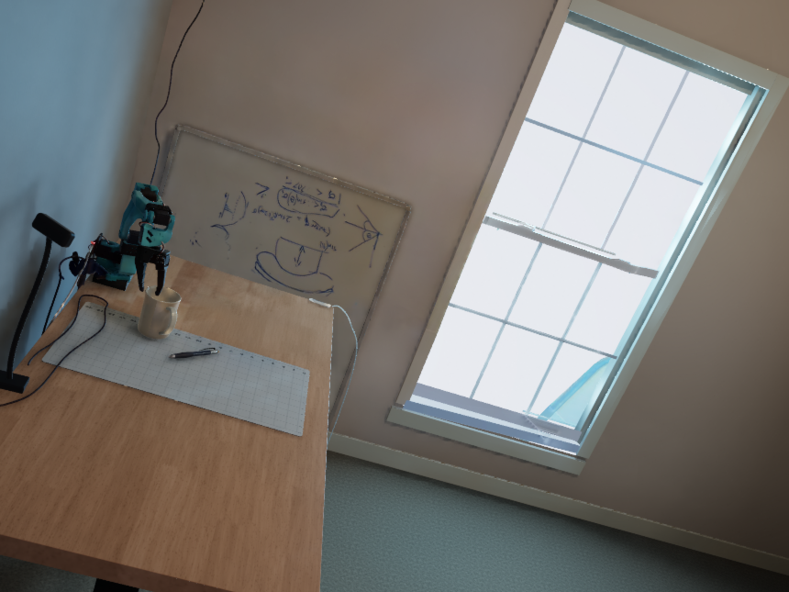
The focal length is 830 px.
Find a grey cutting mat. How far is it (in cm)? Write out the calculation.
Position in the image: (128, 363)
Endpoints: (90, 339), (306, 402)
Apparent size = sqrt((306 - 90)**2 + (402 - 339)**2) = 225 px
Physical size ~ 47.7 cm
Distance = focal length * physical size / apparent size = 830 * 47.7 / 225 = 176.0 cm
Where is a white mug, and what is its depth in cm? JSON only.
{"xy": [163, 308], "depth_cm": 181.3}
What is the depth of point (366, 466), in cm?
340.4
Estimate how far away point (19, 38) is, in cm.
140.1
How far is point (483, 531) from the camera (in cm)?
328.2
